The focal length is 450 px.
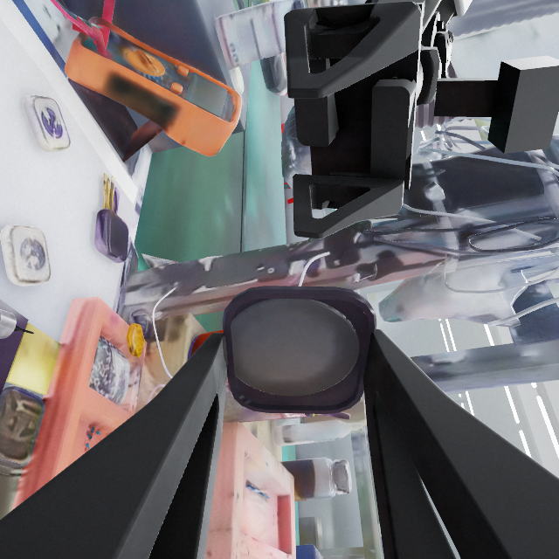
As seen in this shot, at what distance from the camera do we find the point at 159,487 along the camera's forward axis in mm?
62

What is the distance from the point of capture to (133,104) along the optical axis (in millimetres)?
457

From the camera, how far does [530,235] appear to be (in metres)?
0.371

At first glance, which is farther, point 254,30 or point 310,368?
point 254,30

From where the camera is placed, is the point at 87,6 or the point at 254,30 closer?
the point at 87,6

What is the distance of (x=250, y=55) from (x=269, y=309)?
50.2 cm

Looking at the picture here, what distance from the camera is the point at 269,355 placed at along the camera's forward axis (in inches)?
4.37

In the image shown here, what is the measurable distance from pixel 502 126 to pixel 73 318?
343mm

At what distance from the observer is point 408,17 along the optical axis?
0.203 metres

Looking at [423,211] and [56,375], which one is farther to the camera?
[423,211]

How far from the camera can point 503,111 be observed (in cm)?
24.0

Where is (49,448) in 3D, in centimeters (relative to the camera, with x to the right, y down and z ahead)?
(-16.1, 11.8, 31.6)

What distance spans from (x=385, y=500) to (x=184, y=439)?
0.149ft

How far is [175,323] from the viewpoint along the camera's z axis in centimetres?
46.8

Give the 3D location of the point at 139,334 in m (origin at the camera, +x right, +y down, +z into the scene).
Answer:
(-0.133, 0.052, 0.429)

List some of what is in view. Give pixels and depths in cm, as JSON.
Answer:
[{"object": "dark grey cover", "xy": [283, 364], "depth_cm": 11.3}, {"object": "grey electric screwdriver", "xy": [5, 323], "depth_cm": 28.5}, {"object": "white case", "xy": [17, 244], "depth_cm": 32.9}, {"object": "orange multimeter", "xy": [163, 91], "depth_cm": 44.6}]

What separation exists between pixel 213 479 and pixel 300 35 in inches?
7.74

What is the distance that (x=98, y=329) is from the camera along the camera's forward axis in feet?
1.245
